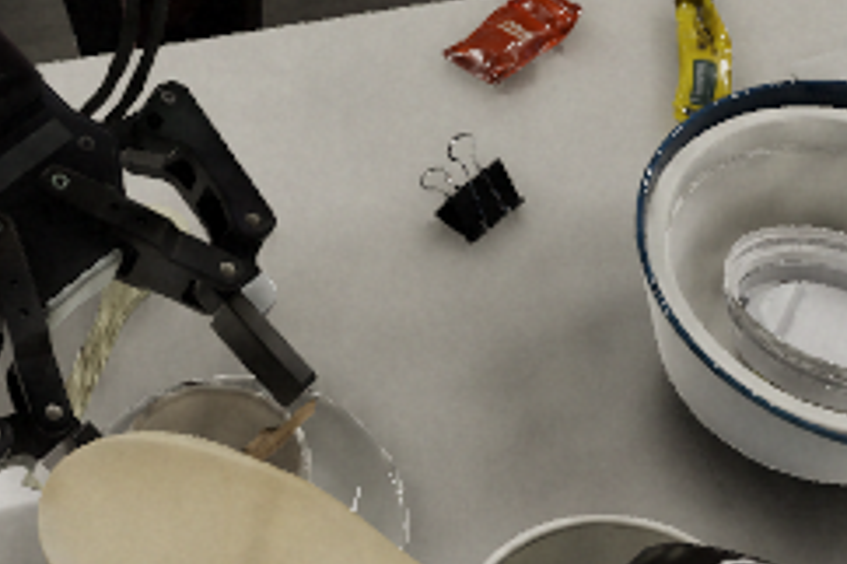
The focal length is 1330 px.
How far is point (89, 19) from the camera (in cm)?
166.4
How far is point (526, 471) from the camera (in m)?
0.509
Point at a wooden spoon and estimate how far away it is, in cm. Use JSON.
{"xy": [117, 520], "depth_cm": 34.1}
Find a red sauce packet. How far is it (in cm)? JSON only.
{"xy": [519, 40], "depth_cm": 61.7}
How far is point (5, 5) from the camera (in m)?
1.856
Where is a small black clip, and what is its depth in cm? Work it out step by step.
Position in the image: (488, 190)
Opposite edges: (444, 220), (498, 157)
Size in pixels = √((498 − 444)² + (220 − 157)²) = 83 px
Physical size ≈ 3.5 cm
Depth = focal length × physical size / size in pixels = 1330 × 3.5 / 83 = 56.1 cm
